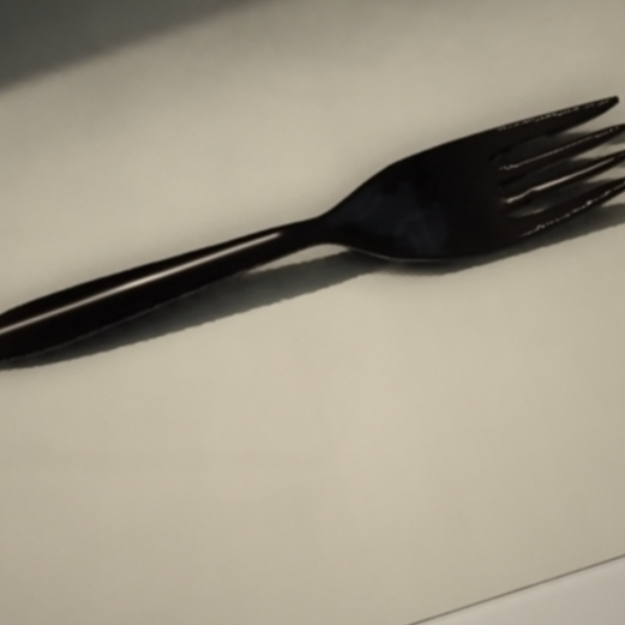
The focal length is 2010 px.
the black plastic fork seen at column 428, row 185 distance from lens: 391 millimeters.
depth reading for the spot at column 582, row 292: 384 millimeters.
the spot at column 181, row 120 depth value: 410 millimeters.
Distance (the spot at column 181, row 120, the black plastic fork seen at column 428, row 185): 55 millimeters.
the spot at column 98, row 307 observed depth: 392 millimeters.
